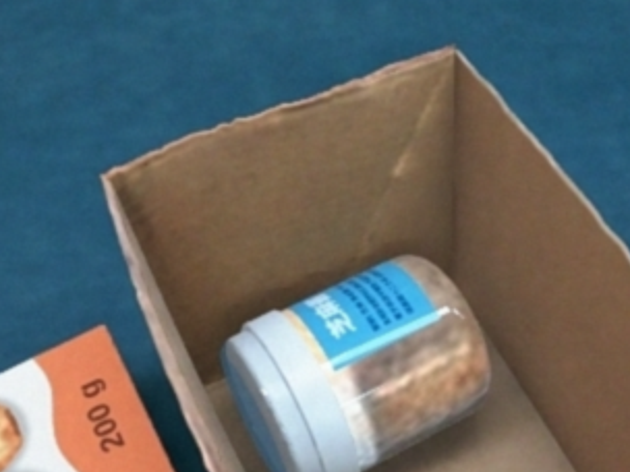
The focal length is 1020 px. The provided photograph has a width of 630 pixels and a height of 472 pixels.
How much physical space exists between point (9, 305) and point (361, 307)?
0.193 m

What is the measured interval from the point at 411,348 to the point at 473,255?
0.242 ft

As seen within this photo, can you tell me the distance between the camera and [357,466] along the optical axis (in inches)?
15.06

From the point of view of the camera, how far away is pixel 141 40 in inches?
23.36

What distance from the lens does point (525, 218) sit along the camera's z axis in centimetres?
37.4

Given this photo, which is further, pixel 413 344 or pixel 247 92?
pixel 247 92

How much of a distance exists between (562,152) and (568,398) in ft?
0.554

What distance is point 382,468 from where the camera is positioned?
0.427 m

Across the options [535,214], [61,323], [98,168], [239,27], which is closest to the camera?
[535,214]

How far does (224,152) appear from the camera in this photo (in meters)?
0.366

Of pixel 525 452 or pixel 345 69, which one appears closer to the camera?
pixel 525 452

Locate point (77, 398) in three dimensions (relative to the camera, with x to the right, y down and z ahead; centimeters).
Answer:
(-9.3, 6.4, 40.6)

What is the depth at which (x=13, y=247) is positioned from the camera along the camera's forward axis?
51.2 centimetres

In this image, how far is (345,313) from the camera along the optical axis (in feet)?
1.272

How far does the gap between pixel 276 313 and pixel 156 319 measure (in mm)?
91

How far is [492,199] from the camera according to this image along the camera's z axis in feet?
1.295

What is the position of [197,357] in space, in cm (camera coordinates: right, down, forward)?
(-5.0, 5.2, 43.8)

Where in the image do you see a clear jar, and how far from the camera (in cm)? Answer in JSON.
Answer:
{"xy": [411, 315], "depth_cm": 38.5}
